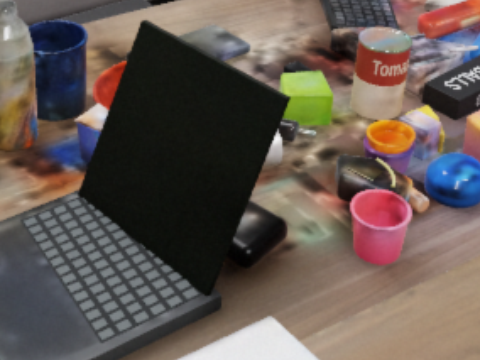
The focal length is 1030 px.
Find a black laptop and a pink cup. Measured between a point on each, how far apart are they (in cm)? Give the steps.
Black laptop: at (44, 294), depth ~ 100.8 cm
Pink cup: at (381, 240), depth ~ 106.1 cm
Difference in the image plane ~ 34.2 cm
Depth difference = 106.1 - 100.8 = 5.3 cm
Distance = sqrt(difference in the image plane**2 + depth difference**2) = sqrt(34.2**2 + 5.3**2) = 34.6 cm
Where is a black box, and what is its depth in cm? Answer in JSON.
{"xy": [467, 78], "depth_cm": 135.0}
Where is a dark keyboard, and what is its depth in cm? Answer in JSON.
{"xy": [357, 4], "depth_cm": 154.6}
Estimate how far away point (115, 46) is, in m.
1.47
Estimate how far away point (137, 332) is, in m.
0.97
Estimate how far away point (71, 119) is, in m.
1.30
